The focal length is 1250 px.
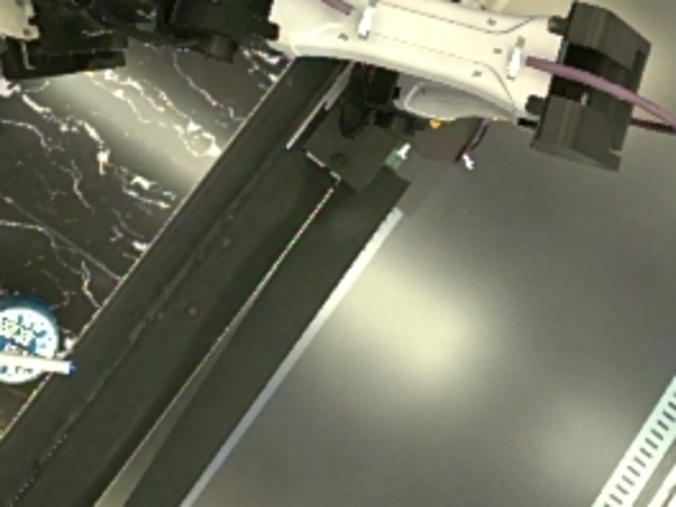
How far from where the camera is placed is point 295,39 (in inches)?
30.47

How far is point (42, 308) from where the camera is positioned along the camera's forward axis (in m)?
1.100

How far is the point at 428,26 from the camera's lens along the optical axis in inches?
29.99

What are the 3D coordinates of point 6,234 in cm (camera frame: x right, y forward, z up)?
(-28.0, 112.8, 1.9)

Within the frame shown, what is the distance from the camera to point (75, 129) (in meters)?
1.130

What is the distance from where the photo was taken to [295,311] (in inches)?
46.76

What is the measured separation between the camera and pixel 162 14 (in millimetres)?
814

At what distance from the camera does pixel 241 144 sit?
3.855ft

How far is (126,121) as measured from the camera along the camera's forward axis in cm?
113.9

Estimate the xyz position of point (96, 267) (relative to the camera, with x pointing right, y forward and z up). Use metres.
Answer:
(-0.209, 1.149, -0.010)

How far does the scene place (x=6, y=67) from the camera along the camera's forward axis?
88.7cm

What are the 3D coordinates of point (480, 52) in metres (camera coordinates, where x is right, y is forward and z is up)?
(0.086, 0.758, 0.123)
